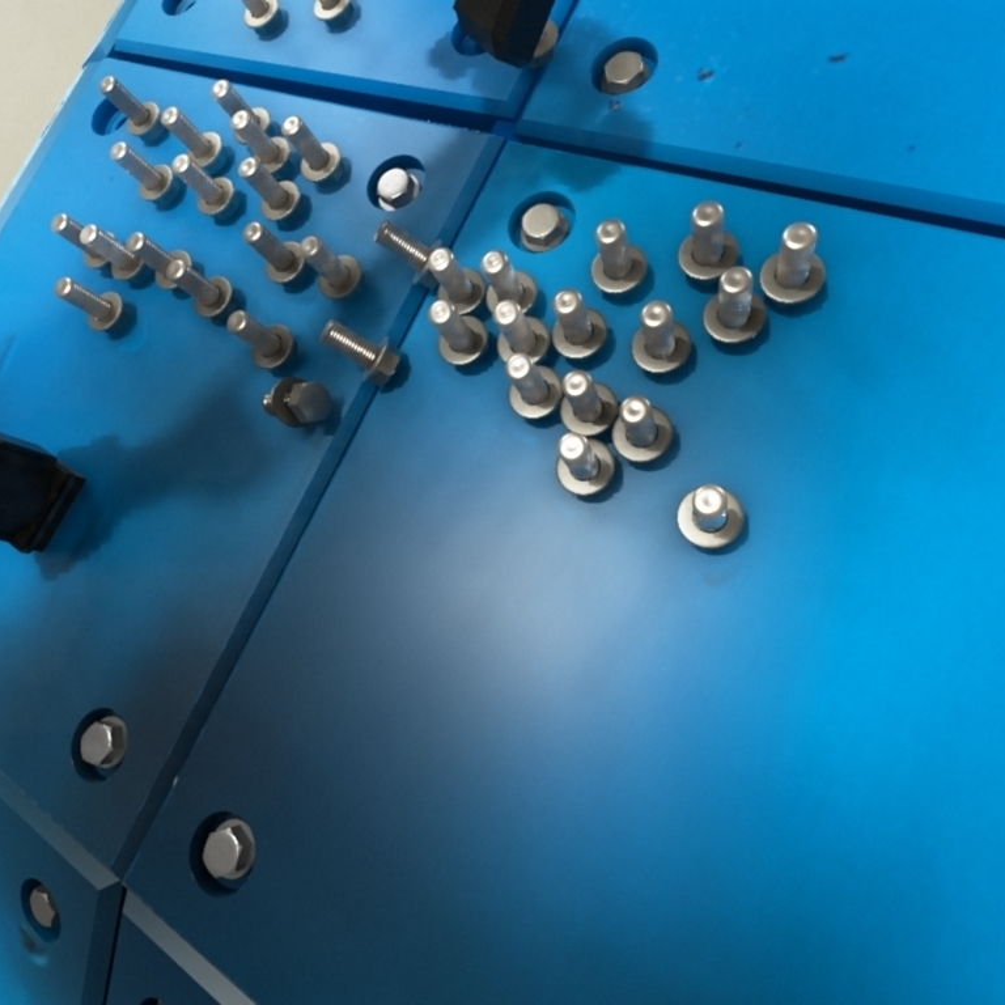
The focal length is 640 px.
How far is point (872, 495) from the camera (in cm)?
31.9
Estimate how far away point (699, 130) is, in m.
0.395
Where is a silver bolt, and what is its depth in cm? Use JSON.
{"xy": [713, 213], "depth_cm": 32.7}
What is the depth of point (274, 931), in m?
0.352
